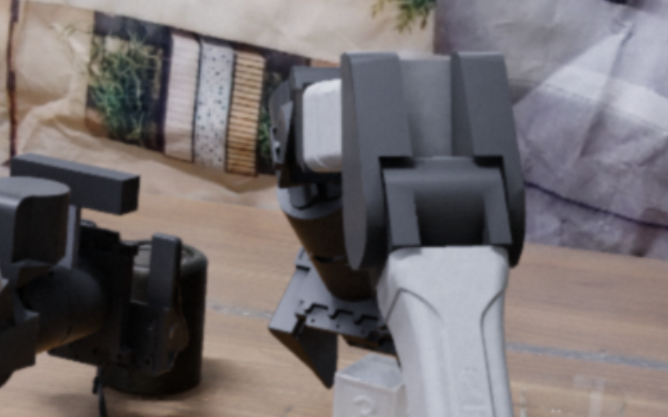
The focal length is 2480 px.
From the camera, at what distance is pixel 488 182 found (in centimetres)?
135.4

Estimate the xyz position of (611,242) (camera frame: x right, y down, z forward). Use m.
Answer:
(0.252, 0.031, 2.247)

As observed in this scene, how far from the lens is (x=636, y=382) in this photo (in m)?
1.950

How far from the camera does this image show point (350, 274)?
1.691 meters

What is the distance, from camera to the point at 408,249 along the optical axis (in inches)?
52.31

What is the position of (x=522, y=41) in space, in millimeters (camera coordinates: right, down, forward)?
(168, -149, 2215)

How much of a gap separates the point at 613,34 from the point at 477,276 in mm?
920

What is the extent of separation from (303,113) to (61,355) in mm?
326

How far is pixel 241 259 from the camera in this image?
7.144ft

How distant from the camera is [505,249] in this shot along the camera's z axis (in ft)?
4.408

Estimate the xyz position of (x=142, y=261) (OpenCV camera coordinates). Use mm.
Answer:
(-144, 40, 1857)

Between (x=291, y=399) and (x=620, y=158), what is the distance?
489 mm

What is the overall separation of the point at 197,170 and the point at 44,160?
591 millimetres

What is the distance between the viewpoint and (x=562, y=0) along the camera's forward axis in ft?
7.217

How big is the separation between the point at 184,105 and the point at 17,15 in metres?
0.174

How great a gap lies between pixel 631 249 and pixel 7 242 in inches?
30.45

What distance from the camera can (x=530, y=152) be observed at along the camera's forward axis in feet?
7.393

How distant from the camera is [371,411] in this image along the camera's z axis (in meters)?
1.783
